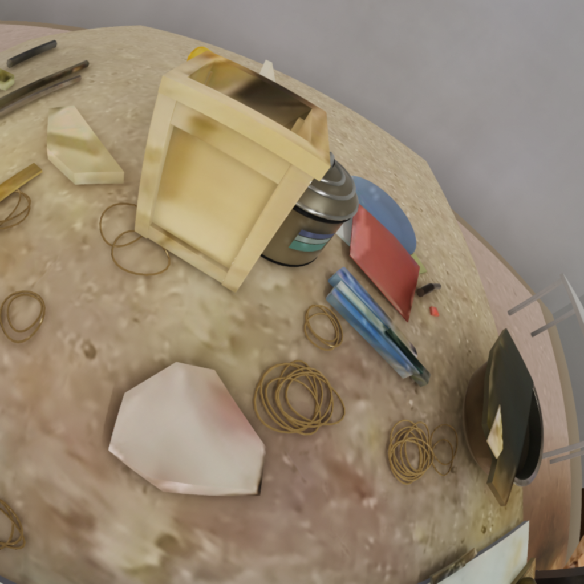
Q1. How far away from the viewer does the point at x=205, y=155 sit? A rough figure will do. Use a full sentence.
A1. The estimated depth of the point at x=205, y=155 from the camera is 17 centimetres.

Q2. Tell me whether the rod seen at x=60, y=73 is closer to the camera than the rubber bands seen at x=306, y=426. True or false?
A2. false

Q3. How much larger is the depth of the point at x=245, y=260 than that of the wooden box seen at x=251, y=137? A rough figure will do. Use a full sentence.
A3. Subtracting the depth of the wooden box seen at x=251, y=137 from that of the point at x=245, y=260 gives 8 centimetres.

